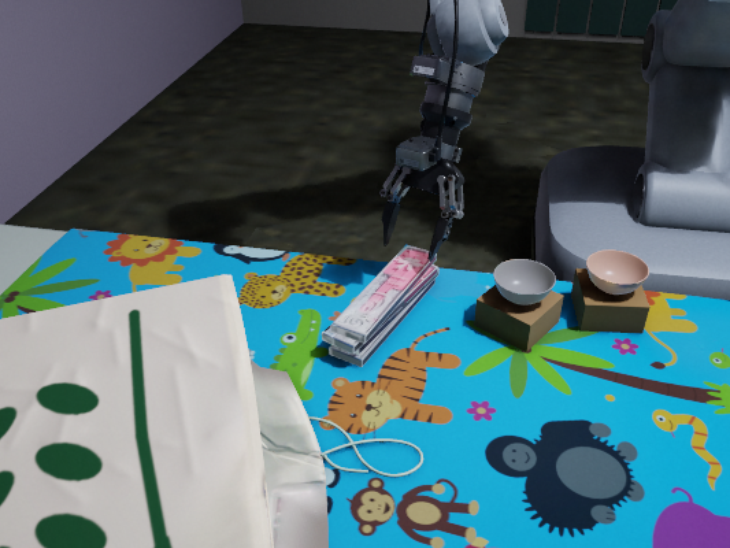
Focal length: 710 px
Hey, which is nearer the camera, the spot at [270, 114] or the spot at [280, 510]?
The spot at [280, 510], by the look of it.
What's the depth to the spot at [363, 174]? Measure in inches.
Approximately 88.6 inches.
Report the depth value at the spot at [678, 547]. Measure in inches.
It's about 26.6 inches away.
